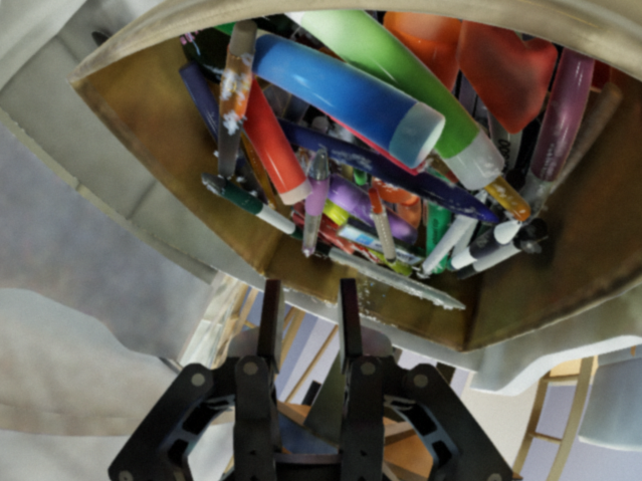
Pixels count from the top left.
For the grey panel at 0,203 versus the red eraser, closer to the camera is the red eraser.
